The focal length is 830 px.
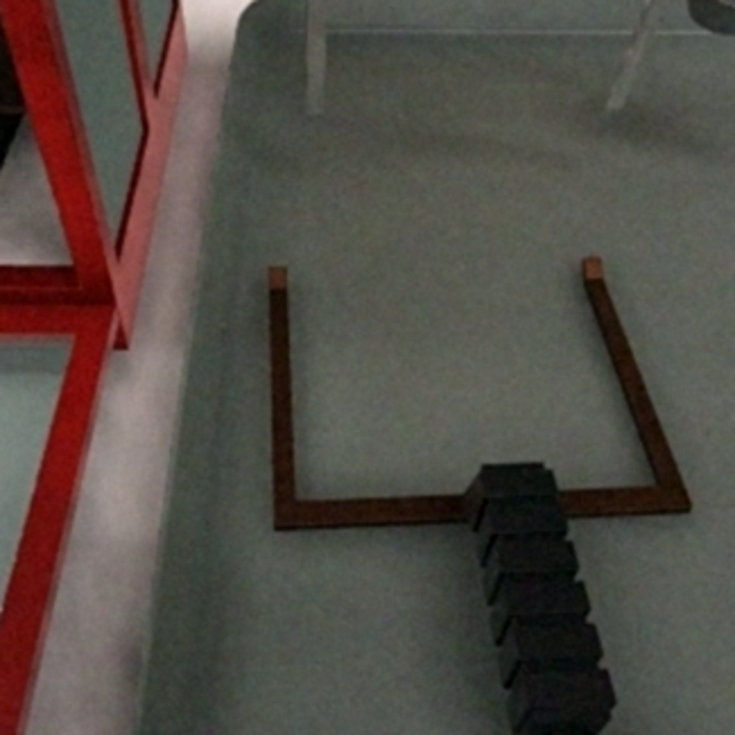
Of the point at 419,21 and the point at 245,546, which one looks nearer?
the point at 245,546

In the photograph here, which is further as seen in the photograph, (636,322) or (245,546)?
(636,322)

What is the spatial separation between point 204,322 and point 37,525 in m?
0.065

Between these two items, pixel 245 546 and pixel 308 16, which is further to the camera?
pixel 308 16

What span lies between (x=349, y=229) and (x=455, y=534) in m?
0.103

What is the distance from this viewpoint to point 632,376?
21.1cm

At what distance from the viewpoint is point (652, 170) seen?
10.71 inches

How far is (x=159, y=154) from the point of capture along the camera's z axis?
252 mm

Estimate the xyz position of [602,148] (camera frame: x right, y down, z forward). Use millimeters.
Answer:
(77, -73, 279)

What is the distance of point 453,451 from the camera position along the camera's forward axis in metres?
0.198

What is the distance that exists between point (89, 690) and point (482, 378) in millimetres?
115

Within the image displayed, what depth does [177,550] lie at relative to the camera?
0.164 meters

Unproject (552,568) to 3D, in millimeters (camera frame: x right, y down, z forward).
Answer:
(31, 34, 145)

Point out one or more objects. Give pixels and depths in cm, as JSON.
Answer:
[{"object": "black utensil", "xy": [543, 609], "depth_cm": 14.0}]

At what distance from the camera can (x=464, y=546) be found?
0.599 feet

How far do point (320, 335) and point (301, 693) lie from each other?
3.62 inches

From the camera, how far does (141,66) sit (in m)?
0.225

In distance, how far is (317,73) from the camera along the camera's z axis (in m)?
0.224
